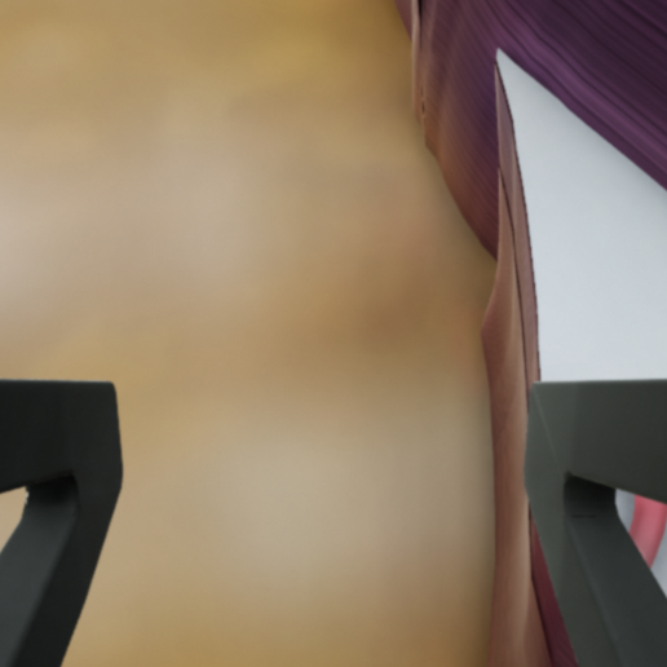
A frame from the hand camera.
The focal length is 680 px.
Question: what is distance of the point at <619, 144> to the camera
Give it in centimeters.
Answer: Around 18.6 cm

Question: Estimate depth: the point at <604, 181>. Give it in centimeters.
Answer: Around 18.3 cm

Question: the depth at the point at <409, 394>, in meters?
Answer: Around 0.264 m

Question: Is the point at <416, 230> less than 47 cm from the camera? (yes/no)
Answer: Yes

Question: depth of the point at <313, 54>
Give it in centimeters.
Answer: Around 34.5 cm

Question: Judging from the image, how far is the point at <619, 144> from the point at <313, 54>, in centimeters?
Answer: Around 20.4 cm

